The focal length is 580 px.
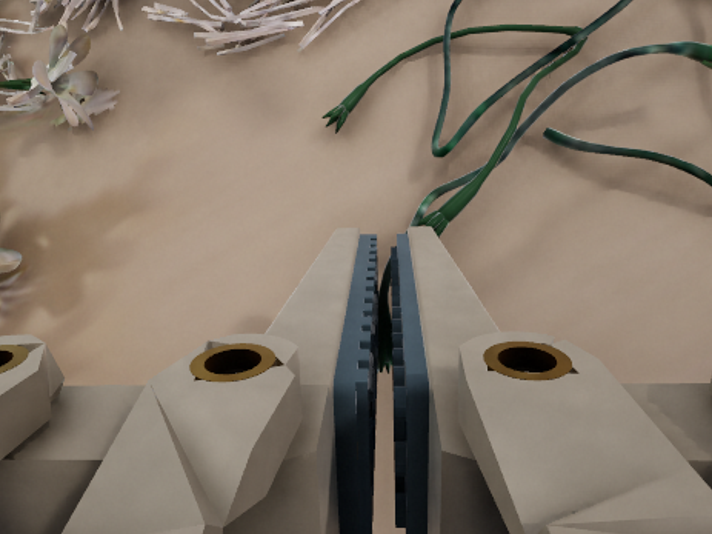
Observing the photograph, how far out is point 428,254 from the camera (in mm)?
84

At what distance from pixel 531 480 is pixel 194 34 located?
0.170 metres

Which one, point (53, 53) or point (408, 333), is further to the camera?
point (53, 53)

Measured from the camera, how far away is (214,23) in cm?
17.2

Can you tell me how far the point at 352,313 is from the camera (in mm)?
65

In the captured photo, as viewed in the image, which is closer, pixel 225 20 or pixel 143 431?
pixel 143 431

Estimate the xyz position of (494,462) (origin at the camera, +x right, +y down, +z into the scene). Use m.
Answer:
(0.008, 0.011, 0.032)

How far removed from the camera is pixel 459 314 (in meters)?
0.062

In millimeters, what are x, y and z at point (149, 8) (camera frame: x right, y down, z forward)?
(-65, -81, 183)

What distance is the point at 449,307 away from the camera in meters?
0.064

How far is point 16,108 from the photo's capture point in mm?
182

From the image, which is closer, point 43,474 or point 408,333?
point 43,474

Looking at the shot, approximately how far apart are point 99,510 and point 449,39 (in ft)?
0.454

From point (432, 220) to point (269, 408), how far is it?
3.06 inches

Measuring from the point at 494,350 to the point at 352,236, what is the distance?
0.057 meters

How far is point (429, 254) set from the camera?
8.4 centimetres

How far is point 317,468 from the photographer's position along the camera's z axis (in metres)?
0.039
